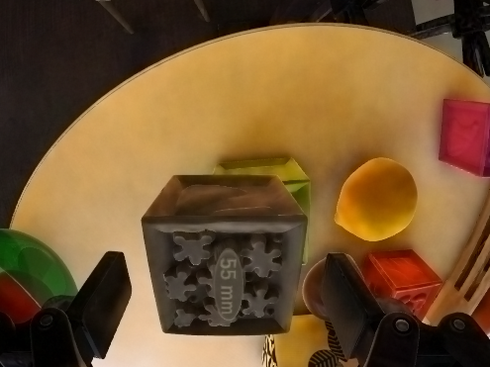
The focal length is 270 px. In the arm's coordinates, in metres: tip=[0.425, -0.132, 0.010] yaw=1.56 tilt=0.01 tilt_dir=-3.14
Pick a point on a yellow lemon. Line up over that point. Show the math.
Yellow lemon: pixel (379, 181)
Going straight down, the gripper lands at: (226, 227)
Offset right in the picture ≈ 0.095 m
Offset up in the picture ≈ 0.022 m
Picture right, in the arm's axes = (cos(yaw), sin(yaw)) = (cos(1.56), sin(1.56)) = (0.011, 1.000)
Picture up, in the arm's axes = (-sin(yaw), cos(yaw)) = (-1.000, 0.011)
Move = offset right × picture right + offset up × picture up = 0.095 × (0.011, 1.000) + 0.022 × (-1.000, 0.011) = (-0.021, 0.095) m
New position = tip + move = (0.425, -0.132) + (-0.021, 0.095) = (0.404, -0.037) m
Distance to move = √((-0.021)² + 0.095²) = 0.097 m
Already lined up (within 0.02 m)? 0.097 ≥ 0.02, so no
